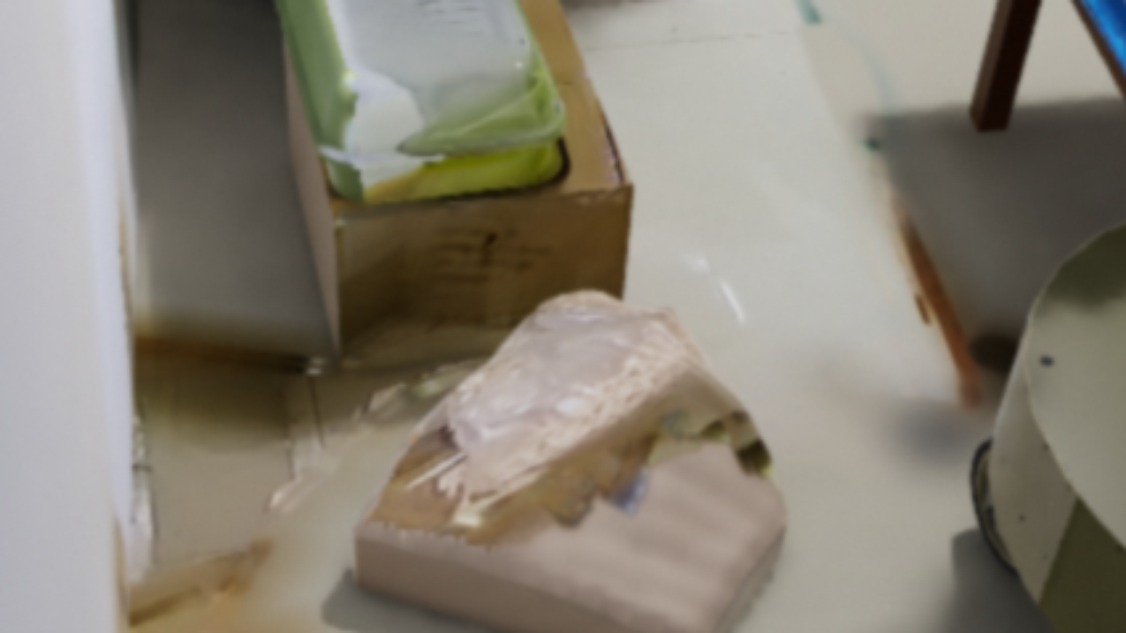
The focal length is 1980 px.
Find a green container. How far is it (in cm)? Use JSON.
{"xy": [425, 83], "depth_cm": 201.2}
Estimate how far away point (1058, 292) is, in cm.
189.9
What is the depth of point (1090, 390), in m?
1.810
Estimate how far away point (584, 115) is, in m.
2.224
